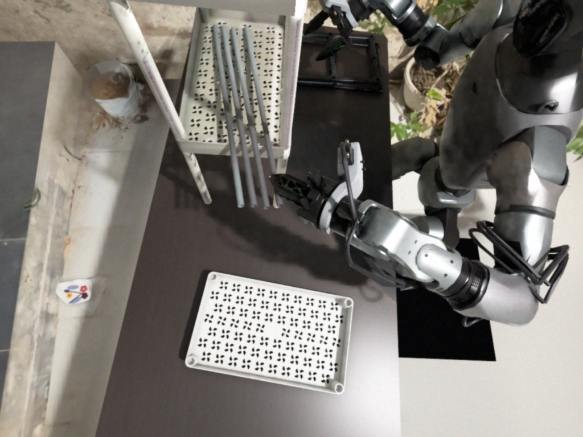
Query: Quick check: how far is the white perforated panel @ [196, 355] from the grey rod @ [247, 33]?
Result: 62.0 cm.
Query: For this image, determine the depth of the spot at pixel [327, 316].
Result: 66.5 cm.
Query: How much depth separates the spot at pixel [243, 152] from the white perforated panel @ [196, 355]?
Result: 14.0 cm.
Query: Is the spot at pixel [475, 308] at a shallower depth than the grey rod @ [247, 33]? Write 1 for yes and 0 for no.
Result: 1
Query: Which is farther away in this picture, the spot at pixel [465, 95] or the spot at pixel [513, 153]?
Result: The spot at pixel [465, 95].
